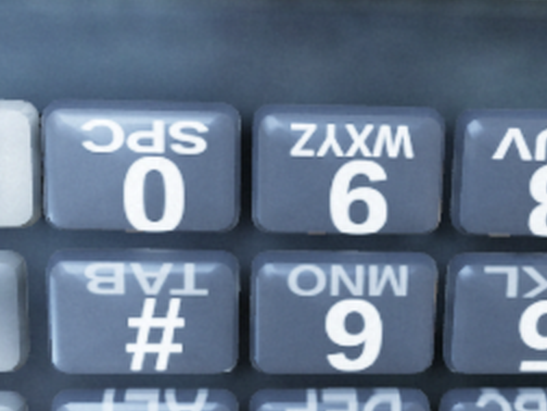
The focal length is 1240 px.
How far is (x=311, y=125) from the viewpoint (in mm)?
54

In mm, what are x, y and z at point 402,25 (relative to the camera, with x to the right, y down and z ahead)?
(6, -8, 55)

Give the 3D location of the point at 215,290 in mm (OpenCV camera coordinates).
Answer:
(-3, 4, 56)

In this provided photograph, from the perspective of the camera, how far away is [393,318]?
0.056m

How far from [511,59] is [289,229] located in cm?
1.3

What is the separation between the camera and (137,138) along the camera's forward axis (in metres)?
0.054

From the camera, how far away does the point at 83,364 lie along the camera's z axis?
0.186 feet

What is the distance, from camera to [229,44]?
5.5 cm

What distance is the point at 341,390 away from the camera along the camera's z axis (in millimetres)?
58

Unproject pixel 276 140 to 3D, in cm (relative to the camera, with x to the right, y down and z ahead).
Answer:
(0.0, -0.3, 5.4)

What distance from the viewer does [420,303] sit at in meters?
0.056

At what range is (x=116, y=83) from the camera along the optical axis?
2.17 inches

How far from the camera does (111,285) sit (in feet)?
0.183
